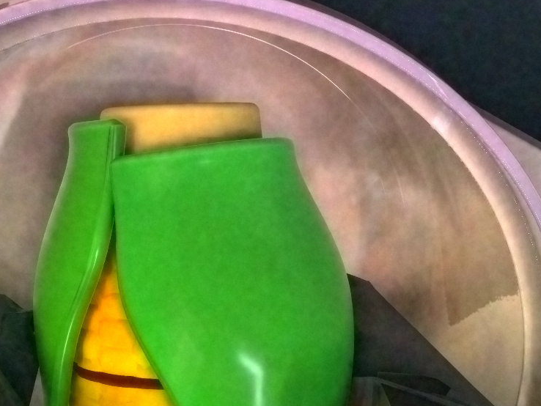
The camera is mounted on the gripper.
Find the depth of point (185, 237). 123 millimeters.
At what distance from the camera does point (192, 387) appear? 120 millimeters.
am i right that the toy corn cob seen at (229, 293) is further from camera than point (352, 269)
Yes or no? No.
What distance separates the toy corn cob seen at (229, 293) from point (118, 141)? 27 millimeters.
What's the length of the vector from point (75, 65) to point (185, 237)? 58 millimeters.
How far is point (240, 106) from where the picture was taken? 135 millimeters.
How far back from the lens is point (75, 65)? 167 millimeters.
